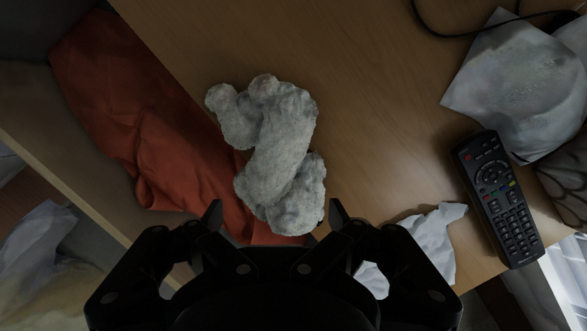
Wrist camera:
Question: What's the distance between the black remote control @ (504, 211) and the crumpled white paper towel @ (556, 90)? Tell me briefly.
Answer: 15.0 cm or so.

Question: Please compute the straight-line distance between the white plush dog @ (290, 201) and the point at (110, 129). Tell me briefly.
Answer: Close to 39.9 cm.

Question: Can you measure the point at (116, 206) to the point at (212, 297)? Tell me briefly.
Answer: Best guess: 42.8 cm.

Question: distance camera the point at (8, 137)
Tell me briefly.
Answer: Looks like 29.4 cm.

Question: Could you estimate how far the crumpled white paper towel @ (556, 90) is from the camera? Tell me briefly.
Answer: Roughly 23.7 cm from the viewpoint.

